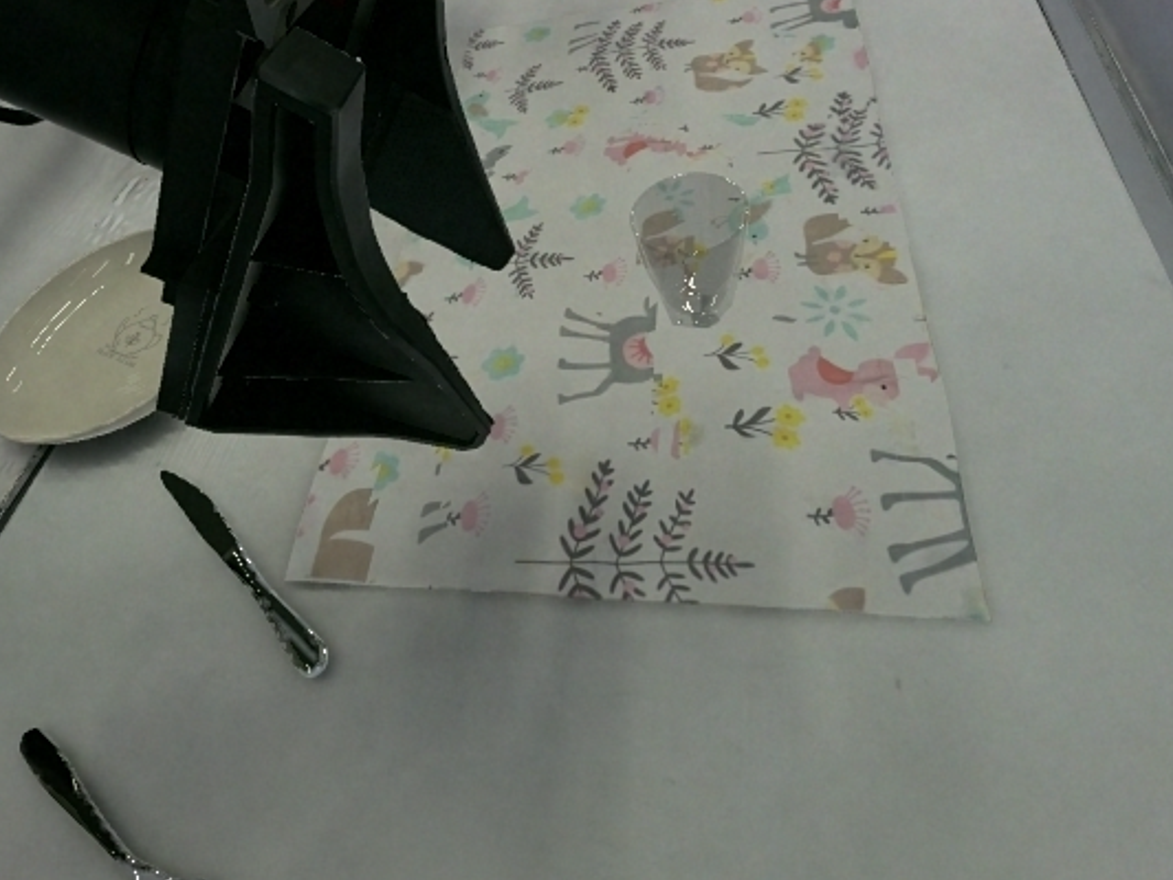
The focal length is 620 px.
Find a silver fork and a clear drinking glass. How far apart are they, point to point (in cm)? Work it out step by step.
Silver fork: at (51, 760), depth ≈ 31.2 cm
Clear drinking glass: at (709, 212), depth ≈ 35.9 cm
Offset across the image ≈ 44.4 cm
Depth offset = 35.9 − 31.2 = 4.7 cm
Straight-line distance = √(offset across the image² + depth offset²) = √(44.4² + 4.7²) = 44.6 cm
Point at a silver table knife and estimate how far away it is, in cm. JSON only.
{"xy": [212, 520], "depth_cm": 37.3}
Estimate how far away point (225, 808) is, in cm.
29.0
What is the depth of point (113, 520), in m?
0.392
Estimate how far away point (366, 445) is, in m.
0.382
